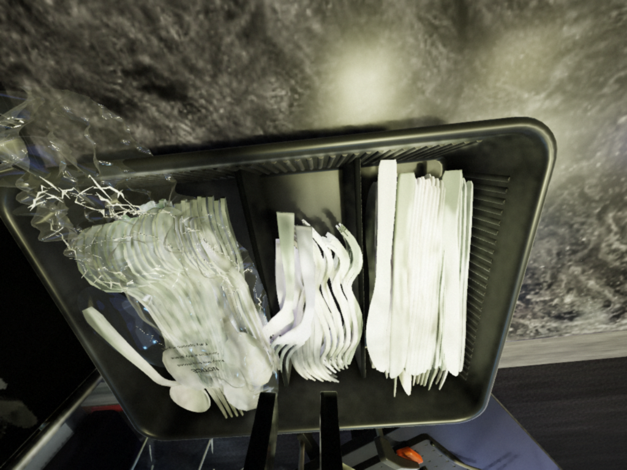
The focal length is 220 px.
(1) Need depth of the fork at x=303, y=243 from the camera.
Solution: around 148 millimetres
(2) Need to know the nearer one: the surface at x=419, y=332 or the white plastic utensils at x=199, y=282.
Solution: the white plastic utensils at x=199, y=282
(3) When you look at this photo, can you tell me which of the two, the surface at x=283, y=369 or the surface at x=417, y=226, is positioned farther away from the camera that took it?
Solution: the surface at x=283, y=369
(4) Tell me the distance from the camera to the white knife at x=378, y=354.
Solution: around 192 millimetres
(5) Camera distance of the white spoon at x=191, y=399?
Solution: around 215 millimetres
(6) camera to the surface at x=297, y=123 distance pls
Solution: around 175 millimetres
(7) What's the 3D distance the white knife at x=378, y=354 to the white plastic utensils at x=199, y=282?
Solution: around 155 millimetres
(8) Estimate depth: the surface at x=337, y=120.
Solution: around 174 millimetres
